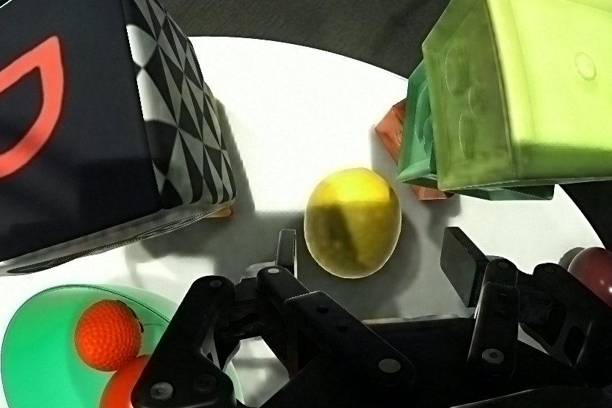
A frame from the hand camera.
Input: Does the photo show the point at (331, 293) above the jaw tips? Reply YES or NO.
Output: NO.
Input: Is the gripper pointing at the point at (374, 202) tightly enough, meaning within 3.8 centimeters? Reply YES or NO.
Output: YES.
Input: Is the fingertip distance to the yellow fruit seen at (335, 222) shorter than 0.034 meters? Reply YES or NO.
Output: YES.
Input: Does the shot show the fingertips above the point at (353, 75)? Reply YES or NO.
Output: NO.
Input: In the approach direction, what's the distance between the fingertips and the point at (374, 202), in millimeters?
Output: 7
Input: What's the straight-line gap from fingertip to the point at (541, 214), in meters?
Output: 0.148
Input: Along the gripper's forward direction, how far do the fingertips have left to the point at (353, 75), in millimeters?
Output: 85
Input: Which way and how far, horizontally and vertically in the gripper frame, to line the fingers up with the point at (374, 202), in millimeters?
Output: 3 to the right, 17 up
